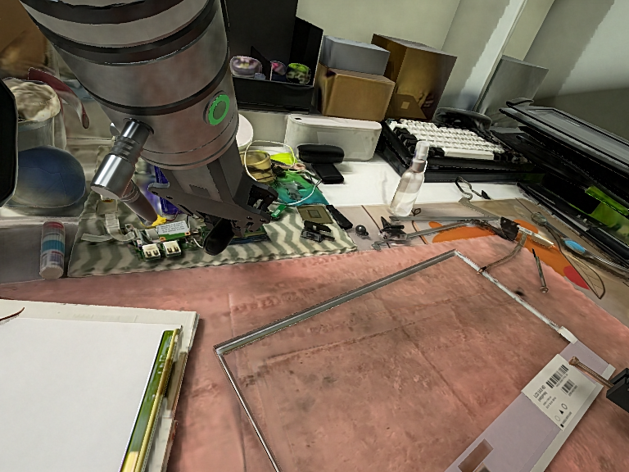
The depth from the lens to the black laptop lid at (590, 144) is forty-nine centimetres.
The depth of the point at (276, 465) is twenty-one centimetres.
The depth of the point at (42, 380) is twenty-one centimetres.
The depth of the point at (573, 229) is fifty-nine centimetres.
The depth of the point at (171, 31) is ten centimetres.
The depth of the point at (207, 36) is eleven centimetres.
